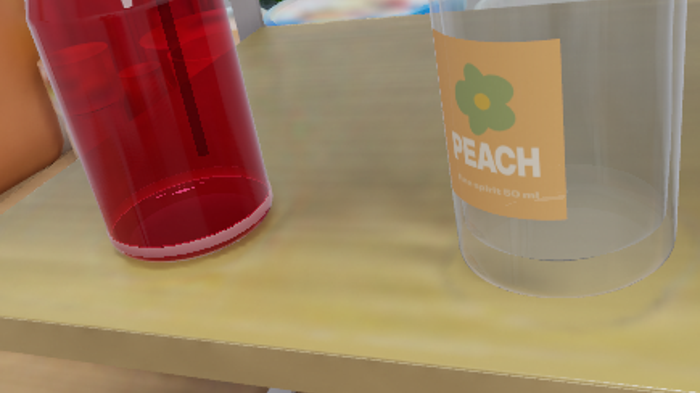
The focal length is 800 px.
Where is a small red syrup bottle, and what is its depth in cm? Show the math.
Pixel: (184, 100)
Opposite edges: (67, 126), (244, 82)
Apparent size = sqrt((244 - 67)**2 + (126 - 82)**2) = 182 px
Actual size ~ 3.8 cm
Depth = focal length * actual size / apparent size = 800 * 3.8 / 182 = 16.7 cm
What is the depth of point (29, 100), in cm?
71.1
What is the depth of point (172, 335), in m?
0.16
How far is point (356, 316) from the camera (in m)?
0.15
